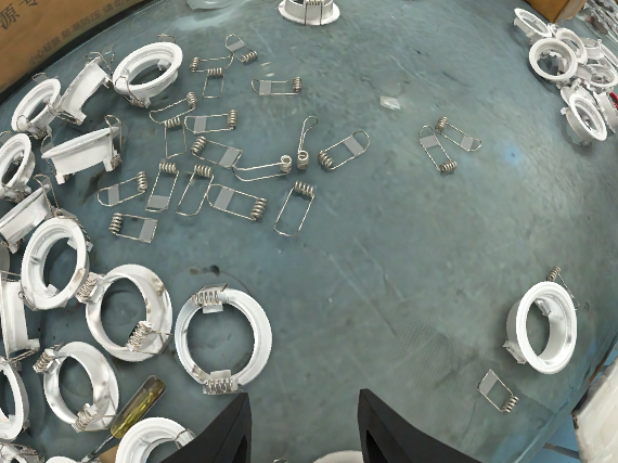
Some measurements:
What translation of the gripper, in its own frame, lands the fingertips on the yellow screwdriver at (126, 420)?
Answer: 4.3 inches left; 2.4 inches down; 1.5 inches forward.
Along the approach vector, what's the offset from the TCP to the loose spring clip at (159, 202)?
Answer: About 4.8 inches.
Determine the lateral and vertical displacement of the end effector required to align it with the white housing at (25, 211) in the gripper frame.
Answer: 7.4 inches left; 2.5 inches up.
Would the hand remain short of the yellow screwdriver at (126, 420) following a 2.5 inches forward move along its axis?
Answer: No
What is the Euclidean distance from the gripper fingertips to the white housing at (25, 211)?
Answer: roughly 8.5 inches
